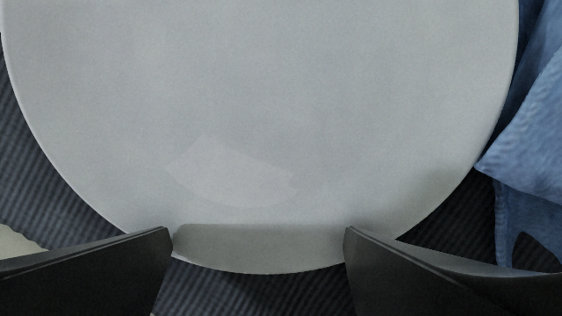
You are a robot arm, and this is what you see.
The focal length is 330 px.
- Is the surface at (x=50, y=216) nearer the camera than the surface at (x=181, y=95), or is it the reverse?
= surface at (x=181, y=95)
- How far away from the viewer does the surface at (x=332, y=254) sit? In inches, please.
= 4.9
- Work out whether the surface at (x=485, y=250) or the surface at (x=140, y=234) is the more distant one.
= surface at (x=485, y=250)
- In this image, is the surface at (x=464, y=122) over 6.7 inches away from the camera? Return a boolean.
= False
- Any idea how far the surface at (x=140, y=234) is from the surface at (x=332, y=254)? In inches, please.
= 2.7
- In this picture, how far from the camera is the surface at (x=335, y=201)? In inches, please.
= 4.7
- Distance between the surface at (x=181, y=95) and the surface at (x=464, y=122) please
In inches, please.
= 3.4
